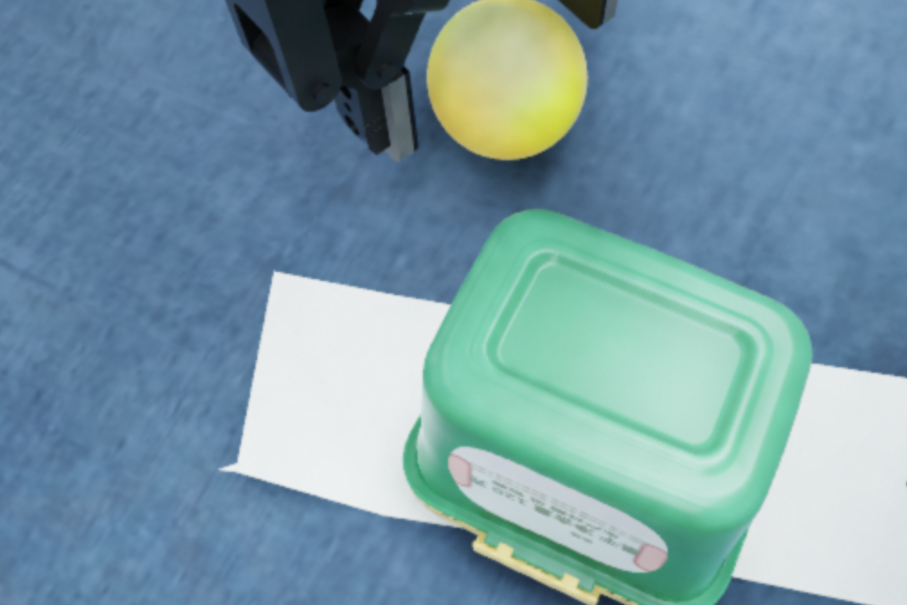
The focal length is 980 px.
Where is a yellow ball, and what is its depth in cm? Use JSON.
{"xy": [522, 103], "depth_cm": 28.5}
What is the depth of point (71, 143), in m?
0.323
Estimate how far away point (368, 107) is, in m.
0.254
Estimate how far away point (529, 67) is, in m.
0.282
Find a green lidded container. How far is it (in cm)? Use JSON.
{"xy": [528, 409], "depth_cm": 20.5}
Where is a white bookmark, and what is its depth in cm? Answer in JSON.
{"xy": [848, 443], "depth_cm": 28.2}
